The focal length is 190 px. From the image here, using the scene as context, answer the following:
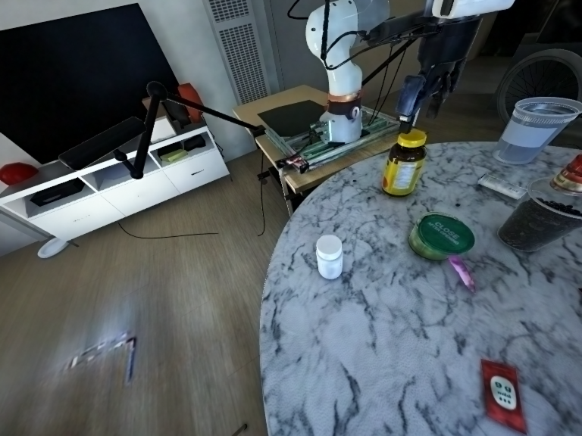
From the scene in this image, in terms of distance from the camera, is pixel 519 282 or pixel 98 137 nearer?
pixel 519 282

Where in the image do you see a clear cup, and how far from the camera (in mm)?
(526, 223), 339 mm

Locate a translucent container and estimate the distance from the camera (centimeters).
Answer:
[519,138], 49.4 centimeters

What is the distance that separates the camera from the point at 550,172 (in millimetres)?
495

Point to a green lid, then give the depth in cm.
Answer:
(449, 228), 35.9 cm

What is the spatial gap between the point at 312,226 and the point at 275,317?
238 millimetres

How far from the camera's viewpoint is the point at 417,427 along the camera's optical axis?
0.250m

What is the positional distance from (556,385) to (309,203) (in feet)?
1.690

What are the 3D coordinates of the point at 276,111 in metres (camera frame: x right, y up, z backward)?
(-0.091, 0.690, -1.223)

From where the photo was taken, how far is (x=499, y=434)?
23.5 centimetres

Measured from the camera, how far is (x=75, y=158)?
1.219 ft

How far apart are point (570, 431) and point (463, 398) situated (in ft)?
0.345

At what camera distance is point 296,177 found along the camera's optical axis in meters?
0.722

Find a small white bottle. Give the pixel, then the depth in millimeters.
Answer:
[330, 266], 358 millimeters

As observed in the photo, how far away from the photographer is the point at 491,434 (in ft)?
0.774

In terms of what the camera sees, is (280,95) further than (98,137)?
Yes

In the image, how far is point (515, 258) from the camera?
0.369 metres

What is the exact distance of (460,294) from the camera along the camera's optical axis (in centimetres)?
34.4

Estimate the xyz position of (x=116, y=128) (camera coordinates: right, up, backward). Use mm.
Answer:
(-390, 200, -421)

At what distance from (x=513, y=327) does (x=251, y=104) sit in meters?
1.658

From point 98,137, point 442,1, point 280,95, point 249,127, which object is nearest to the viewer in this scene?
point 442,1
